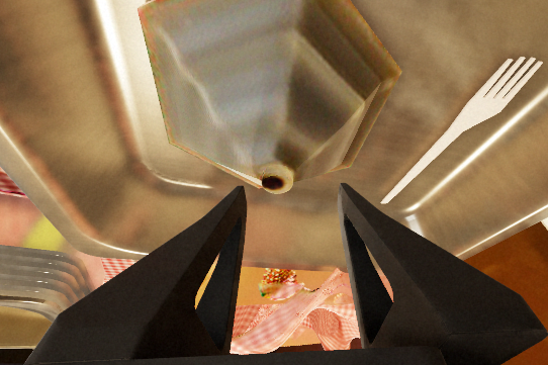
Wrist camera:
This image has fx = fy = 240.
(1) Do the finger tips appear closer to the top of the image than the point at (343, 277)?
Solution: yes
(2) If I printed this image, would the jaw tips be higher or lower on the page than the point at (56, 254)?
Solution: higher
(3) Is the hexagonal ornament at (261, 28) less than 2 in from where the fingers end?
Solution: no
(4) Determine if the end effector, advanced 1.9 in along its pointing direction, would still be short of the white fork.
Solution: yes
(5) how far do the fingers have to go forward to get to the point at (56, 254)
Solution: approximately 1.4 in
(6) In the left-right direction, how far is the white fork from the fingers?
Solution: right 5.3 in
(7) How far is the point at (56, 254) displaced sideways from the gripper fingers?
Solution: left 7.7 in
